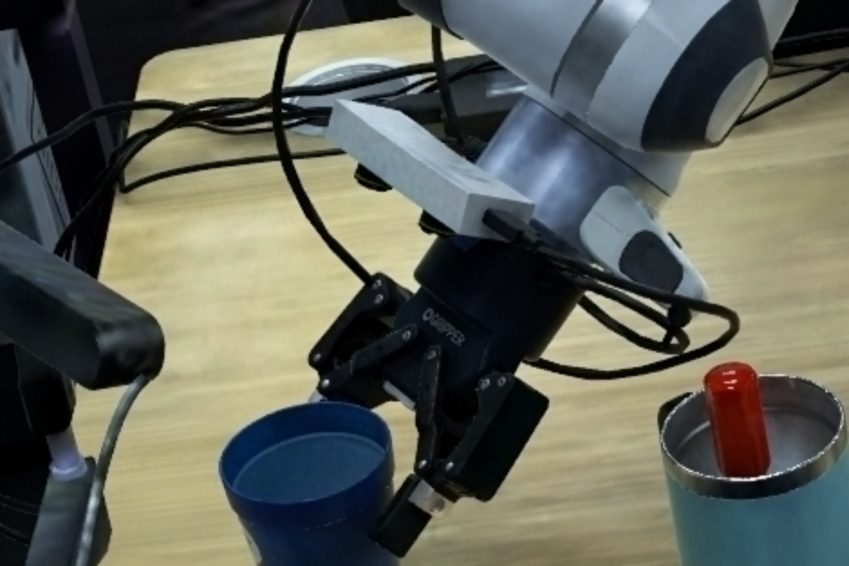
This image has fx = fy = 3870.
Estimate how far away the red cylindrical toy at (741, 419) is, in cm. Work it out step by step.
Real size ≈ 2.5 cm
Opposite edges: (710, 425), (763, 416)
Apparent size = √((763 − 710)² + (425 − 416)²) = 54 px
Distance from the camera = focal length × real size / apparent size = 3870 × 2.5 / 54 = 179.2 cm
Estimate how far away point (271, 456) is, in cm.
190.5
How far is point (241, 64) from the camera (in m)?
2.466
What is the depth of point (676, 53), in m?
1.729
